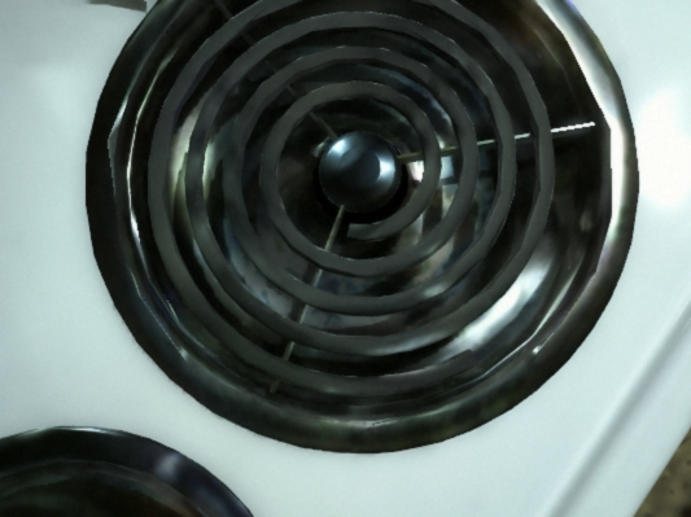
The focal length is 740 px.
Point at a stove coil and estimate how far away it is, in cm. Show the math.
Location: (359, 162)
Edges: (165, 99), (519, 274)
Span in pixels = sqrt((519 - 165)^2 + (274 - 99)^2) = 395 px
Real span: about 16.2 cm
Depth = focal length * real span / span in pixels = 740 * 16.2 / 395 = 30.3 cm
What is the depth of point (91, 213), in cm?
31.4
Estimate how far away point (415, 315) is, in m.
0.33
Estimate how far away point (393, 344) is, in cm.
29.2
